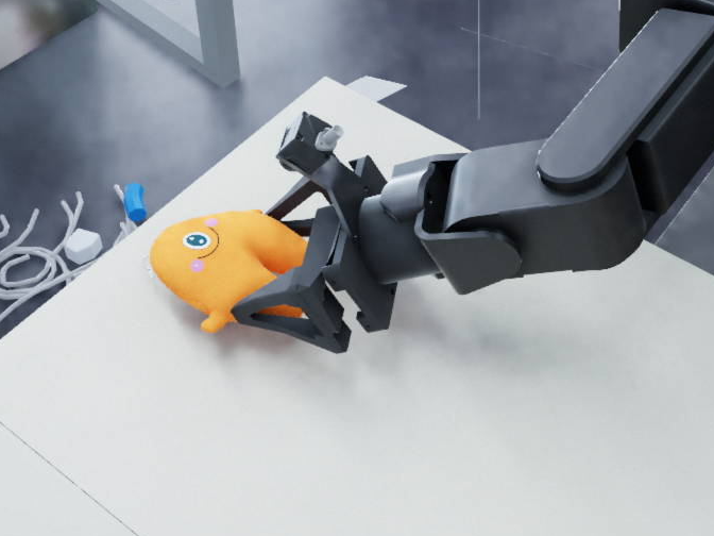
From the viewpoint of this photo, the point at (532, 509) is 70.2 centimeters away.
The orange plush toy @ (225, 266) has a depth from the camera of 74.2 centimeters.
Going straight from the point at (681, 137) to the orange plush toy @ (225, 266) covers 29.6 centimeters.
